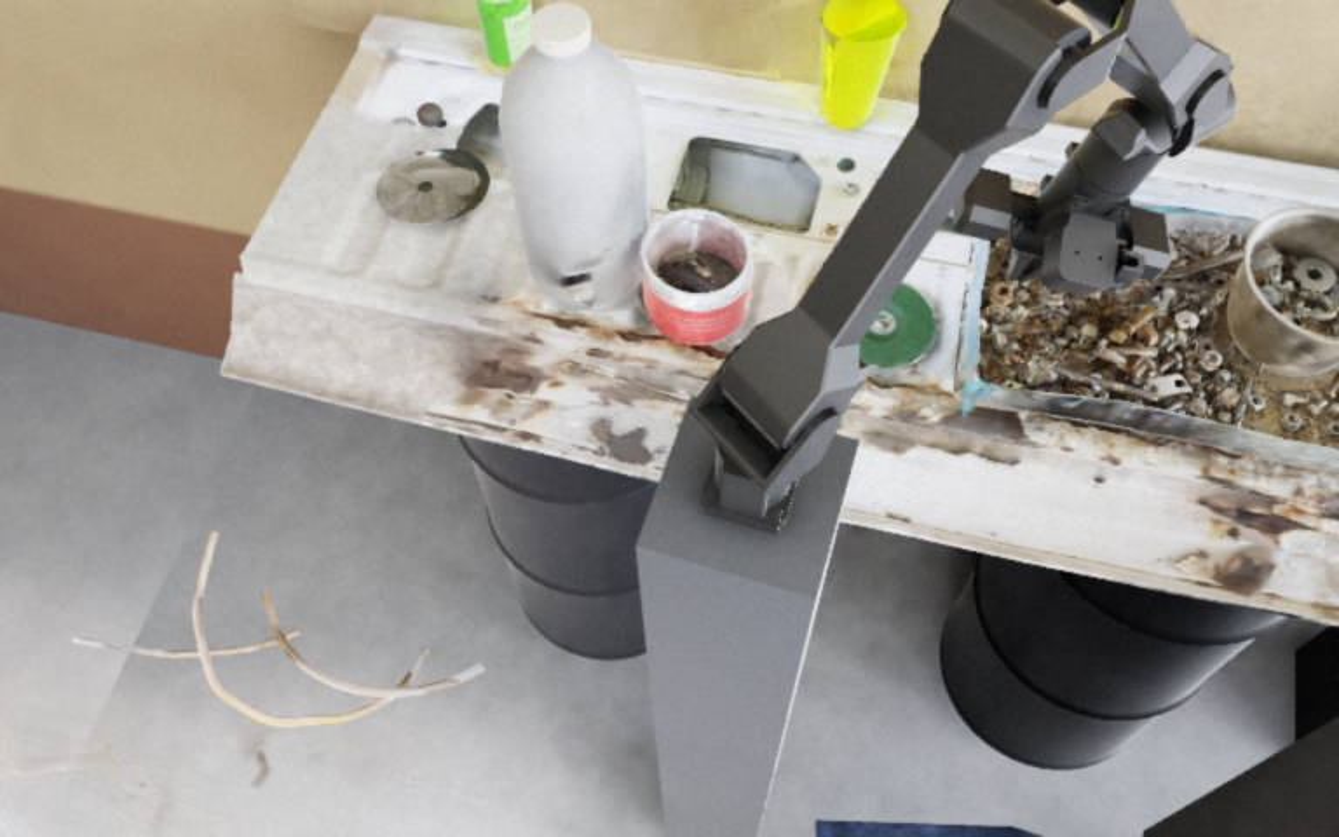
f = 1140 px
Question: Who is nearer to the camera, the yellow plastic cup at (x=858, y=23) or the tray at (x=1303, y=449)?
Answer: The tray.

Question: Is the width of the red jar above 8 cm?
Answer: Yes.

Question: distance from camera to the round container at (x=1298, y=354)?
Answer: 96.5 cm.

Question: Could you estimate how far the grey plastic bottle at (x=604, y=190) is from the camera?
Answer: 94.7 cm.

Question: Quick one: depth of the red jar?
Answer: 107.2 cm.

